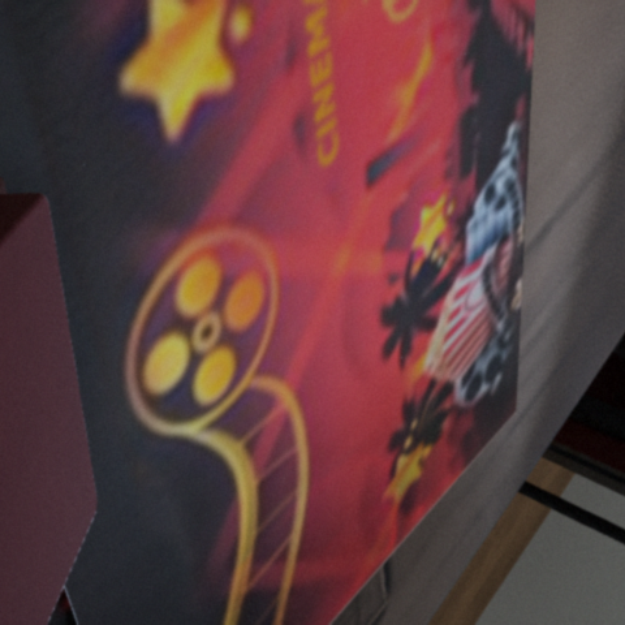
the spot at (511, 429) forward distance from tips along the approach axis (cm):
14.9
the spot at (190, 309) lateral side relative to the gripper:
left
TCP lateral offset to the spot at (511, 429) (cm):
2.0 to the right
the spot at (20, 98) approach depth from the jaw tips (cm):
2.2
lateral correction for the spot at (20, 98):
left
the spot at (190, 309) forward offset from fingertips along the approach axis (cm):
4.1
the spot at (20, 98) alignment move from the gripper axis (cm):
3.2 to the left and 1.1 up
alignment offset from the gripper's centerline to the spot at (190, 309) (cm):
2.3 to the left and 1.6 down
